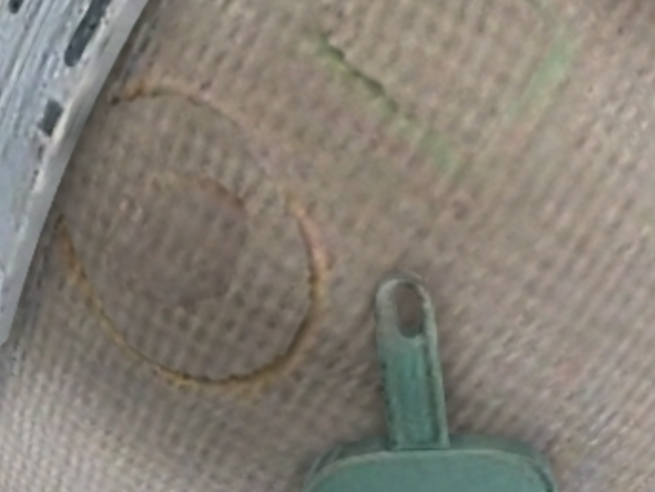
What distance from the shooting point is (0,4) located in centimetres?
17.7

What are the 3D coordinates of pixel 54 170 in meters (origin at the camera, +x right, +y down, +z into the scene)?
(-0.115, -0.028, 0.200)

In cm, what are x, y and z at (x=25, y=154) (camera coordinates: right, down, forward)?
(-12.7, -3.3, 19.4)

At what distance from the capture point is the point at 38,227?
0.216 meters

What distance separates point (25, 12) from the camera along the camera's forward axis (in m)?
0.176

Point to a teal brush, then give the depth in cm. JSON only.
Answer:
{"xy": [401, 485], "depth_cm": 22.1}

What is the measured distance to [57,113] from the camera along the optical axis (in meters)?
0.190

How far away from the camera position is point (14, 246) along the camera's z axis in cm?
20.8

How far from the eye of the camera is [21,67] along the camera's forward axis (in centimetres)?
18.4

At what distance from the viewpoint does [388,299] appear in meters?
0.194

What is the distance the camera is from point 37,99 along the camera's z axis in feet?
0.609
